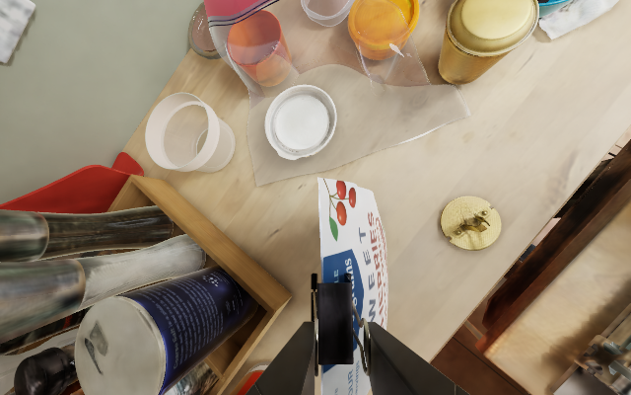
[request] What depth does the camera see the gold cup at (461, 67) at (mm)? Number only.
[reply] 227
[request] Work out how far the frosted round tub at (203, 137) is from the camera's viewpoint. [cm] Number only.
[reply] 33.9
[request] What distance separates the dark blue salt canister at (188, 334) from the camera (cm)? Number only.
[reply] 17.6
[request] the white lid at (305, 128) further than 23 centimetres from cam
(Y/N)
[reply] Y
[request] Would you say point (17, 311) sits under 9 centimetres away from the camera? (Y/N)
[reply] N
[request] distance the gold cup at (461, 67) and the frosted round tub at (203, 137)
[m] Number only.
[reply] 0.339
